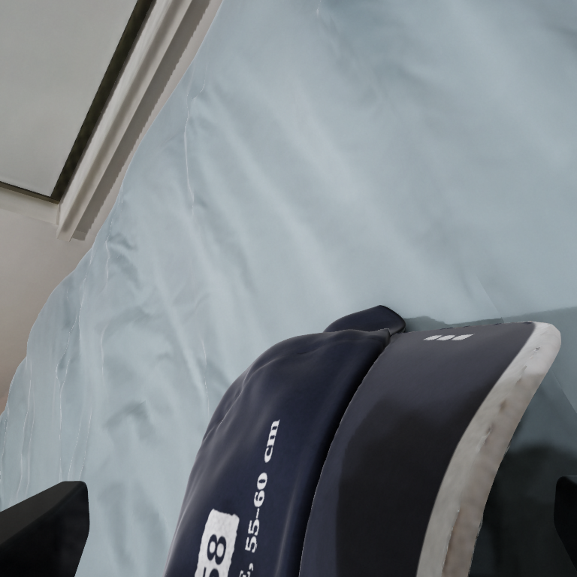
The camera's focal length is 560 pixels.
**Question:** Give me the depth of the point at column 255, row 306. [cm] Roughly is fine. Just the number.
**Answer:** 37

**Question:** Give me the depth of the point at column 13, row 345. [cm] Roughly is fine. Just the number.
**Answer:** 160

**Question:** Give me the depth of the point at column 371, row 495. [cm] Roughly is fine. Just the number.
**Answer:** 11

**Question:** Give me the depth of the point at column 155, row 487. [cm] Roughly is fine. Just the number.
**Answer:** 46

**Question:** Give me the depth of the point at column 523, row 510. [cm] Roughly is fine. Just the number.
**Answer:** 18

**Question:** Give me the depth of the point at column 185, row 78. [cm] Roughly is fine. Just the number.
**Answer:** 60

